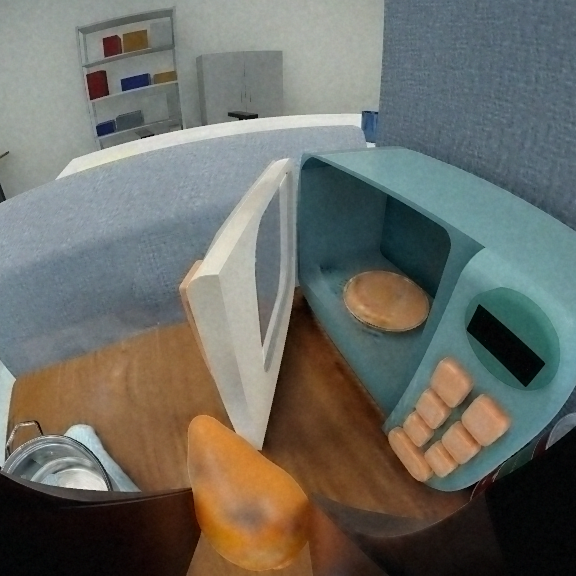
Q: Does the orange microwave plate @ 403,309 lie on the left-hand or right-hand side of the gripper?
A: Right.
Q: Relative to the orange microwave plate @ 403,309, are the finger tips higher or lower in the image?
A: Lower.
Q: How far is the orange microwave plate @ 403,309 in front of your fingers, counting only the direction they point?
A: 6.0 inches.
